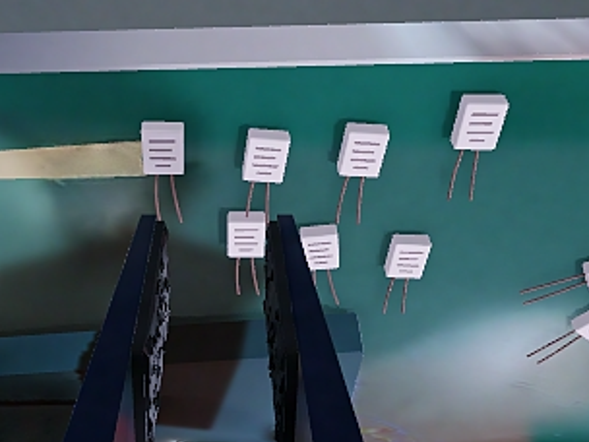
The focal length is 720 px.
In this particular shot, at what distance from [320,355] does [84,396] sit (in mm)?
38

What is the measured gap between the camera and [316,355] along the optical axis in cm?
12.2

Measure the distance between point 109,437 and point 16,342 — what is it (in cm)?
15.0

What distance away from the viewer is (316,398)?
0.11 metres

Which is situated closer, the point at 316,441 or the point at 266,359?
the point at 316,441

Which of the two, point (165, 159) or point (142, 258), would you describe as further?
point (165, 159)

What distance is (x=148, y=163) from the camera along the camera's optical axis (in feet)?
0.61

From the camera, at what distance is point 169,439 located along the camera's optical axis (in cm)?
26.1

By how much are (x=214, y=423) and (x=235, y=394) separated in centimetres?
2.0

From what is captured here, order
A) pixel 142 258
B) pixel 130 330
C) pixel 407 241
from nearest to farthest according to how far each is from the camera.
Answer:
1. pixel 130 330
2. pixel 142 258
3. pixel 407 241

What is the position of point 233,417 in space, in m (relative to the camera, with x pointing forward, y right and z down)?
(0.254, -0.021, 0.067)

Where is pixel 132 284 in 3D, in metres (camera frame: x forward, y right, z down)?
(0.138, -0.031, 0.012)

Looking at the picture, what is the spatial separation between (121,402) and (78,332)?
5.41 inches

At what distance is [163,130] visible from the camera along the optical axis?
179mm

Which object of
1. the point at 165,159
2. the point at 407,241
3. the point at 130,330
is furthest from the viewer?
the point at 407,241

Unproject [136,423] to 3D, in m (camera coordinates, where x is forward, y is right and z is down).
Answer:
(0.126, -0.028, 0.035)

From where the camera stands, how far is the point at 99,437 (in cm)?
10.2

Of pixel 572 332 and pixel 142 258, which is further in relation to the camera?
pixel 572 332

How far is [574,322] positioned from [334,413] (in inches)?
6.48

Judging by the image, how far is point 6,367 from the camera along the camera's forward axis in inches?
9.05

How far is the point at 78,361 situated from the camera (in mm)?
231

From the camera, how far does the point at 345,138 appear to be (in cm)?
18.7
